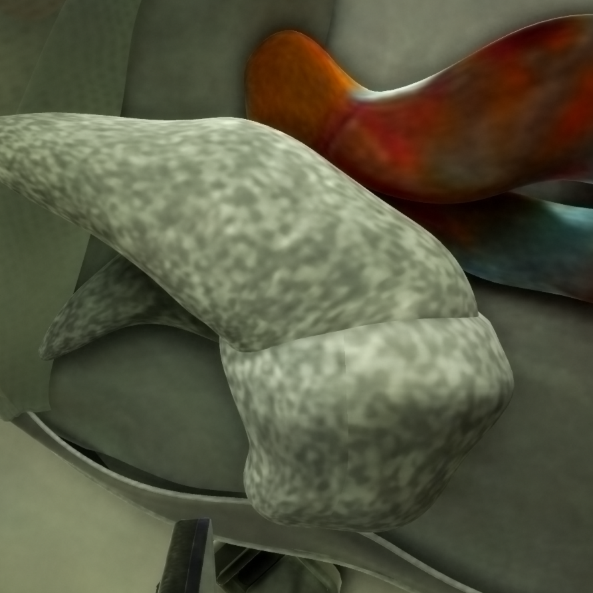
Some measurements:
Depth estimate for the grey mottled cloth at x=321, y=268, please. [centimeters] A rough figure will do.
19 cm
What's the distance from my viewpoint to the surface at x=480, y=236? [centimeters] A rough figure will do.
23 cm
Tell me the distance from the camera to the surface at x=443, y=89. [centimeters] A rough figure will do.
21 cm
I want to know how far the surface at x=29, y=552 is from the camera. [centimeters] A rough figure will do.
37 cm
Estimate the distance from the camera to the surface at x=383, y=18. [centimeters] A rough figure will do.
24 cm
